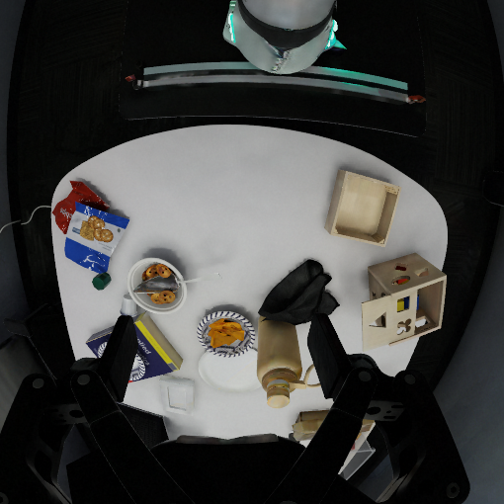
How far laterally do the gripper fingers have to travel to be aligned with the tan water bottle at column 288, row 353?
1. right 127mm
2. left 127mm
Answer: 1. right 127mm
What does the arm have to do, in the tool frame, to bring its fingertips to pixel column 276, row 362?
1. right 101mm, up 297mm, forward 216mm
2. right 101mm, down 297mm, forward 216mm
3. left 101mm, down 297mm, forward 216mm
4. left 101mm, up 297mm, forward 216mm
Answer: 2. right 101mm, down 297mm, forward 216mm
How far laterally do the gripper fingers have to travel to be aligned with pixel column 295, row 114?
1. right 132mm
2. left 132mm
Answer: 1. right 132mm
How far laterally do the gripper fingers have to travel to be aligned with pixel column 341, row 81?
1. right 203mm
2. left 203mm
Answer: 1. right 203mm
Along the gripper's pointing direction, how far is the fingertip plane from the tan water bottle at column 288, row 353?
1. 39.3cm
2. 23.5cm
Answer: 2. 23.5cm
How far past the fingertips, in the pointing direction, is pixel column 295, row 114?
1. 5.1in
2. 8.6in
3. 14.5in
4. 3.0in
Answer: 3. 14.5in
